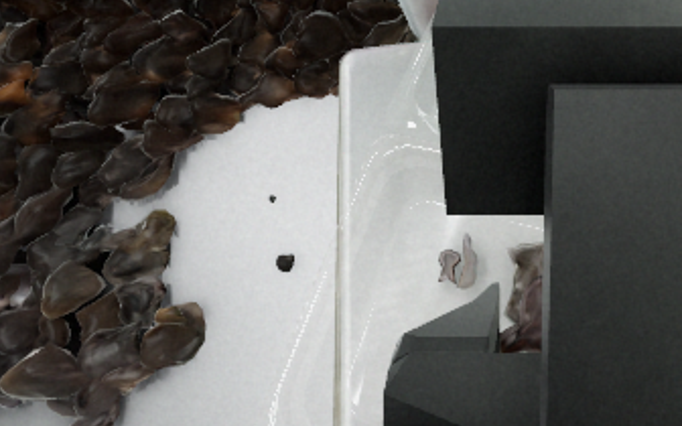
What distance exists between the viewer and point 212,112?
1.365 ft

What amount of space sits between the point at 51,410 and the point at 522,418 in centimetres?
38.0

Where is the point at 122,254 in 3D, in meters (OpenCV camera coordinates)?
(-0.133, 0.019, 0.404)

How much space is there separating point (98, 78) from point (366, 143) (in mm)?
268

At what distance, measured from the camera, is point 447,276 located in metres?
0.232

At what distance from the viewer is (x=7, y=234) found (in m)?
0.414

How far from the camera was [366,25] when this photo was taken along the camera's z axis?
395 millimetres

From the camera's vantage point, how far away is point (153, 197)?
0.430 m

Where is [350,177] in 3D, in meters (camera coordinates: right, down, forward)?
(0.011, -0.022, 0.272)

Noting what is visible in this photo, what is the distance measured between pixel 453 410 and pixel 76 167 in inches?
15.79

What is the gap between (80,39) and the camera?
0.455 metres

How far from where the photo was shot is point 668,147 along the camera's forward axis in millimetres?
34

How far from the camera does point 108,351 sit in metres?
0.382

